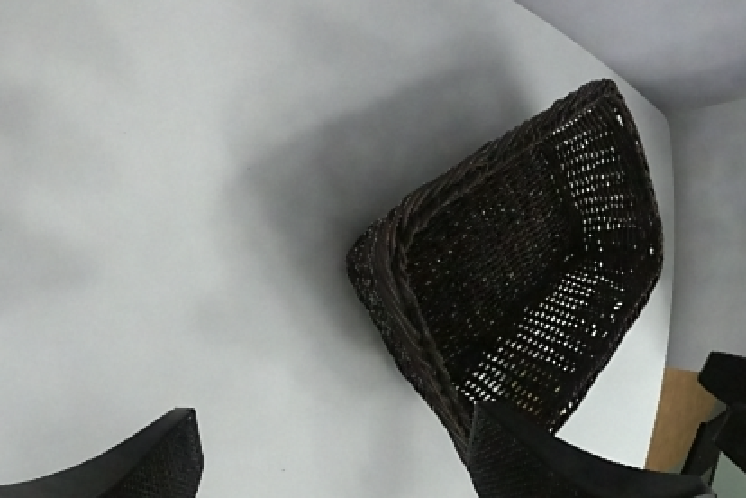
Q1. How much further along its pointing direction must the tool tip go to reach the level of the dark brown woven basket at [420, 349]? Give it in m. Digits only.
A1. 0.09

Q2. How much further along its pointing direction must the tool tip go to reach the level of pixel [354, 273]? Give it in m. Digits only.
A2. 0.18

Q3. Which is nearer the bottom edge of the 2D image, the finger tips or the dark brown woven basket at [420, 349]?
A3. the finger tips

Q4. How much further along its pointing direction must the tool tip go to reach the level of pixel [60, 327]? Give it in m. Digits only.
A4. 0.11

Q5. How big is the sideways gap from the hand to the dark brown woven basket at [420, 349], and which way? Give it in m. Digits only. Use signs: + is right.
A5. +0.04

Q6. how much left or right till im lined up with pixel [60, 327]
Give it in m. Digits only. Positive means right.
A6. -0.17

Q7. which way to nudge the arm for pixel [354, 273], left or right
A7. right

